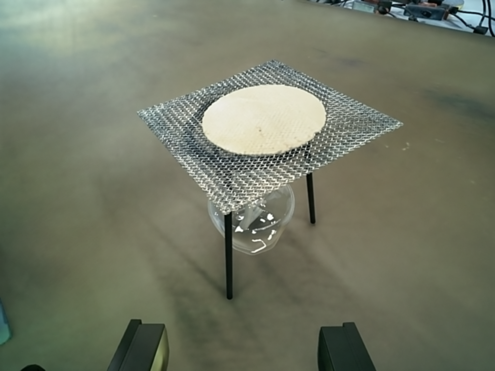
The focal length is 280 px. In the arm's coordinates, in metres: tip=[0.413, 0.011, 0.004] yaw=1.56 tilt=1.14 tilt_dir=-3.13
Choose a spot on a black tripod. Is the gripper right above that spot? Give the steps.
Black tripod: pixel (229, 285)
Going straight down, the gripper lands at: (252, 363)
Gap right in the picture ~ -0.017 m
Gap up in the picture ~ 0.049 m
Picture right, in the arm's axes = (cos(yaw), sin(yaw)) = (cos(1.56), sin(1.56)) = (0.011, 1.000)
Picture up, in the arm's axes = (-sin(yaw), cos(yaw)) = (-1.000, 0.011)
Move = gap right * picture right + gap up * picture up = -0.017 * (0.011, 1.000) + 0.049 * (-1.000, 0.011) = (-0.049, -0.016) m
New position = tip + move = (0.413, 0.011) + (-0.049, -0.016) = (0.364, -0.005) m
Length of the move = sqrt((-0.049)**2 + (-0.016)**2) = 0.052 m
Lined up (within 0.02 m)? 0.052 >= 0.02, so no
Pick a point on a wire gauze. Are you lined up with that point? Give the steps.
Wire gauze: pixel (256, 126)
Going straight down, the gripper lands at: (252, 363)
Gap right in the picture ~ 0.010 m
Gap up in the picture ~ 0.101 m
Picture right, in the arm's axes = (cos(yaw), sin(yaw)) = (cos(1.56), sin(1.56)) = (0.011, 1.000)
Picture up, in the arm's axes = (-sin(yaw), cos(yaw)) = (-1.000, 0.011)
Move = gap right * picture right + gap up * picture up = 0.010 * (0.011, 1.000) + 0.101 * (-1.000, 0.011) = (-0.101, 0.011) m
New position = tip + move = (0.413, 0.011) + (-0.101, 0.011) = (0.312, 0.022) m
Length of the move = sqrt((-0.101)**2 + 0.011**2) = 0.102 m
Lined up (within 0.02 m)? 0.102 >= 0.02, so no
